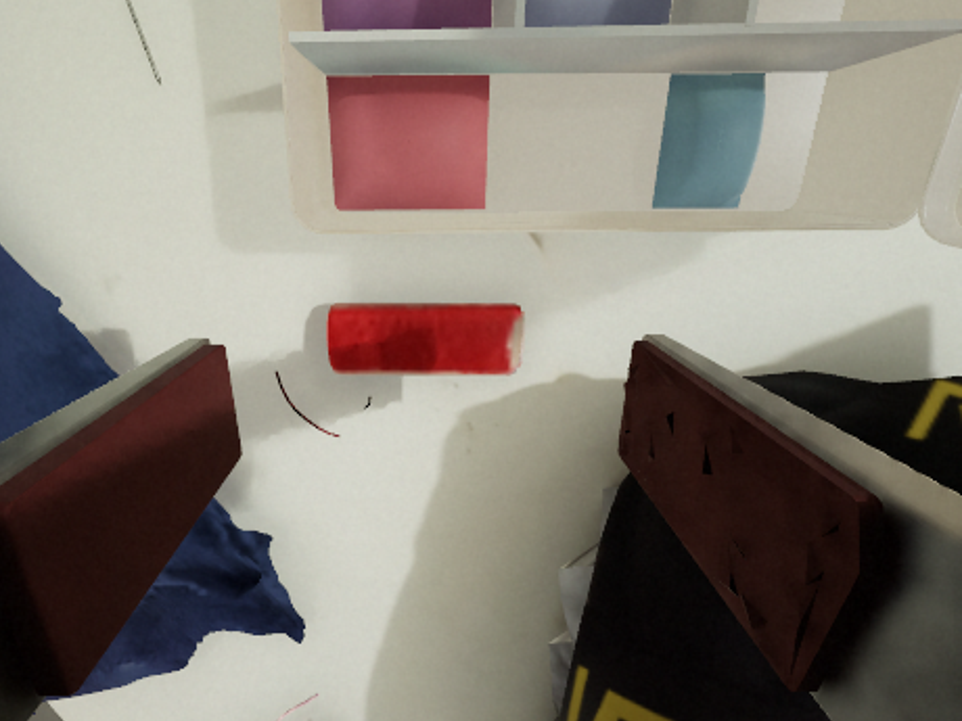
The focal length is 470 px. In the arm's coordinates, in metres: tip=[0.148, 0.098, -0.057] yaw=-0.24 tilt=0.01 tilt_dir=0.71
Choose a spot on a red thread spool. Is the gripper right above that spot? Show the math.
Red thread spool: at (410, 331)
Going straight down, the gripper lands at: (425, 332)
Offset right in the picture ≈ -0.004 m
Offset up in the picture ≈ 0.000 m
Picture right, in the arm's axes = (cos(yaw), sin(yaw)) = (cos(-0.24), sin(-0.24)) = (0.971, -0.238)
Picture up, in the arm's axes = (-sin(yaw), cos(yaw)) = (0.238, 0.971)
Move = offset right · picture right + offset up · picture up = -0.004 · (0.971, -0.238) + 0.000 · (0.238, 0.971) = (-0.004, 0.001) m
Target = tip + move = (0.148, 0.098) + (-0.004, 0.001) = (0.144, 0.099) m
Distance to move = √((-0.004)² + 0.001²) = 0.004 m
Lined up (within 0.02 m)? 0.004 < 0.02, so yes
